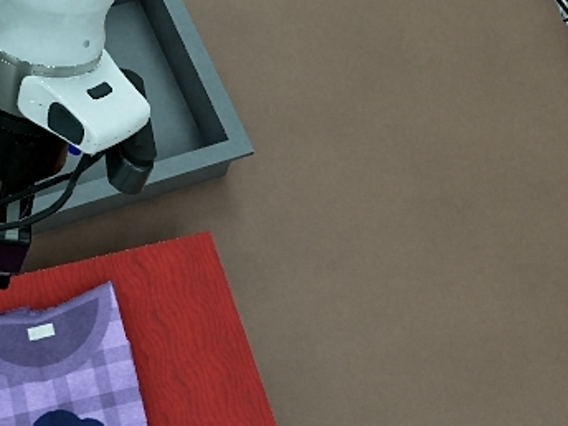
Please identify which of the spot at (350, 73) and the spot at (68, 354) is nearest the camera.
spot at (68, 354)
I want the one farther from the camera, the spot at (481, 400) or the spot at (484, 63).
spot at (484, 63)
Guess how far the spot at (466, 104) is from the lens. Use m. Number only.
1.35
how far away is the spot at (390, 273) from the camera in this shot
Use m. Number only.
1.22
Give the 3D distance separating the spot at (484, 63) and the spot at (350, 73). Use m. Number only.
0.19
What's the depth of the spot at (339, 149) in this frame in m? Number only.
1.27
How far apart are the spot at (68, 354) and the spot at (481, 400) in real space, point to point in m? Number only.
0.47
